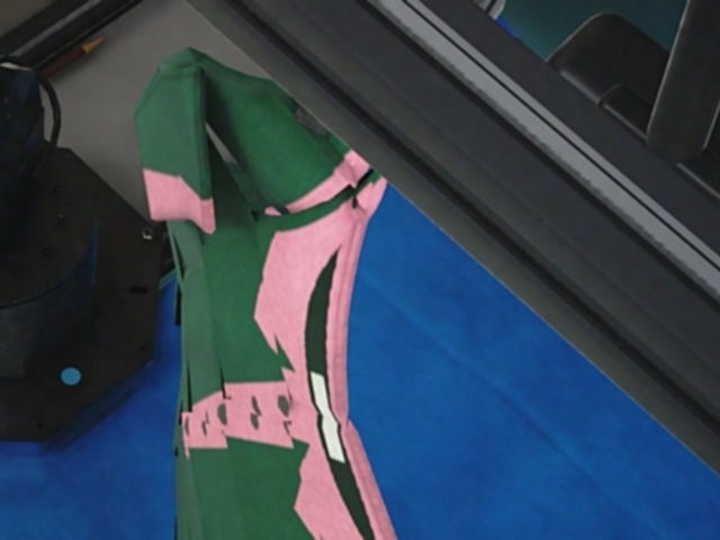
### The pencil at (47,71) — depth, in metres?
About 1.59 metres.

### ok so the short-sleeved garment at (294,209) and the surface at (397,401), which one is further away from the camera in this shot
The surface at (397,401).

### At what distance from the camera does the surface at (167,489) appear, in metres?
About 1.44 metres.

